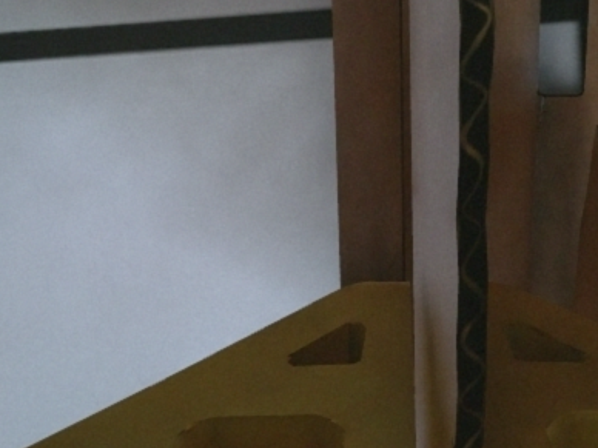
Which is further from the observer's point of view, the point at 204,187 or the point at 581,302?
the point at 204,187

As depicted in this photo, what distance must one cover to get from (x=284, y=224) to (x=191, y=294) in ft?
0.062

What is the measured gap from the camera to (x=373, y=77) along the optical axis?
105mm

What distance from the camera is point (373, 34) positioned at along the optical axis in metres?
0.104

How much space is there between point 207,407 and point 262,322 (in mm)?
97

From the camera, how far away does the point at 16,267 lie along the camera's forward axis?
0.589ft

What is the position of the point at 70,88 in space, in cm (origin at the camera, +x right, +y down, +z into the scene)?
(-3.3, -1.9, 16.7)

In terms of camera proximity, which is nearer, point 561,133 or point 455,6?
point 455,6

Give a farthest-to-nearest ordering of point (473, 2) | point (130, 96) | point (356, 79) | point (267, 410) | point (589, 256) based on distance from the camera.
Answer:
point (130, 96)
point (589, 256)
point (356, 79)
point (267, 410)
point (473, 2)

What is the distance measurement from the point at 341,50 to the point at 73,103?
72 millimetres

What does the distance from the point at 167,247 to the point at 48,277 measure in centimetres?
2.0

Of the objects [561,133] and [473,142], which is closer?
[473,142]

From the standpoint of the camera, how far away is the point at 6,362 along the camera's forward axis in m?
0.186

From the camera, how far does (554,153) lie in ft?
0.502

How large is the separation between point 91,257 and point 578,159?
2.89 inches

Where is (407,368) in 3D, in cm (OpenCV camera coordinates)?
(0.7, 1.0, 8.0)

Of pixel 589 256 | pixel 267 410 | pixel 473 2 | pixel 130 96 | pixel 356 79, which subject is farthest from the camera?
pixel 130 96

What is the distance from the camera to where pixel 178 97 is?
164 millimetres

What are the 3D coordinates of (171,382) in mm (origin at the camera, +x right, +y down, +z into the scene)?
(-9, 11, 79)

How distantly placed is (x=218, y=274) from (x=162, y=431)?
9.9 cm

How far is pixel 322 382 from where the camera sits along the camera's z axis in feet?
0.257

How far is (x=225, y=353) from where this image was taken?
0.082 meters

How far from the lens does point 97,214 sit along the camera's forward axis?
6.83 inches
